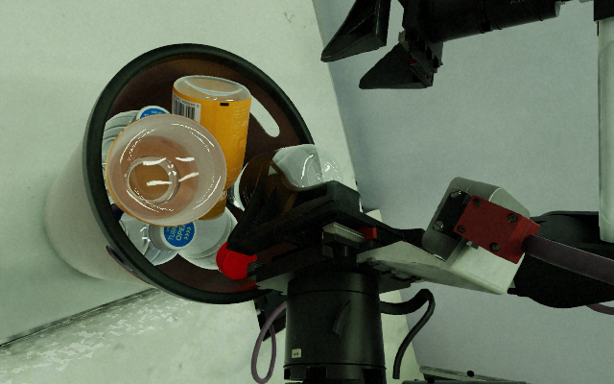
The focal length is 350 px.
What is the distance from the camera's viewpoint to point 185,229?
0.272 m

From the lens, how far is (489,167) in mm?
655

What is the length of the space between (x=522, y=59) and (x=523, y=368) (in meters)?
0.565

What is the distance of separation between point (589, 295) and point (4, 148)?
0.586 m

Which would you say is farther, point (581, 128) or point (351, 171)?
point (351, 171)

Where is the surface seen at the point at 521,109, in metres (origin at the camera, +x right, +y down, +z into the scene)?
(0.369, -0.141, 0.608)

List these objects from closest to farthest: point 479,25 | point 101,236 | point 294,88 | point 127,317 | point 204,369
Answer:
point 101,236, point 479,25, point 127,317, point 204,369, point 294,88

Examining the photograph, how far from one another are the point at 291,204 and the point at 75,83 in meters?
0.386

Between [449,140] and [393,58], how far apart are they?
332 mm

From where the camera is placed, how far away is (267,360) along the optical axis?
1.777ft

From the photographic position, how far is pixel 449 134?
0.696 m

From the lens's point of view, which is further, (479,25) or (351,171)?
(351,171)

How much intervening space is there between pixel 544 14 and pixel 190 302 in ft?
1.625

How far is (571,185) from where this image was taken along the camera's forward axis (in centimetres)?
57.6

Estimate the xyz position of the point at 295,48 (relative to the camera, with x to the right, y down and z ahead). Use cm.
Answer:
(-2.5, -30.1, 74.1)

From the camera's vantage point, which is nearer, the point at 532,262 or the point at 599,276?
the point at 599,276

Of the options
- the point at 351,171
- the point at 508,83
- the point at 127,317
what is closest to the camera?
the point at 127,317

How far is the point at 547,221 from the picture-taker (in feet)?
1.203

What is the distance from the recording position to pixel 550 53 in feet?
1.867

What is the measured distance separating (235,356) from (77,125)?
0.370m

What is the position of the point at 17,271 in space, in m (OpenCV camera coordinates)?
(-0.298, 0.082, 0.364)

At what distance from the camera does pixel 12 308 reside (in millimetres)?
356

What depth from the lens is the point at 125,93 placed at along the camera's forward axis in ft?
0.905
